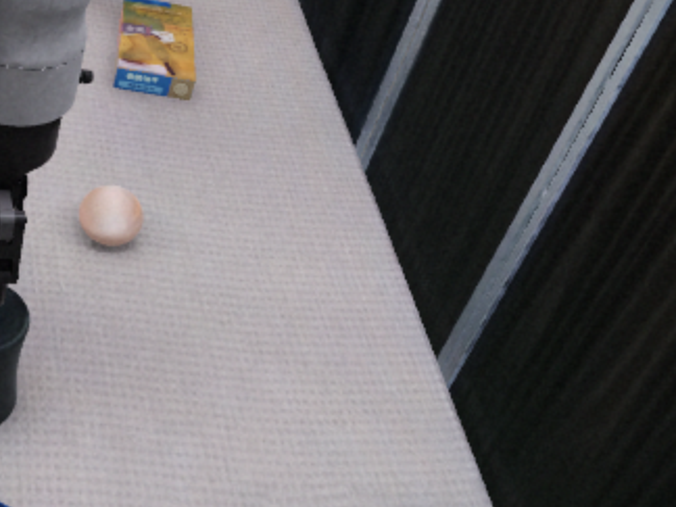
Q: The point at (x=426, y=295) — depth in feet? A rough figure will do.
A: 6 feet
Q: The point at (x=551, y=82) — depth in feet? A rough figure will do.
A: 5 feet
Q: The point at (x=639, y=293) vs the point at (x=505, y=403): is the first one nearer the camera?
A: Yep
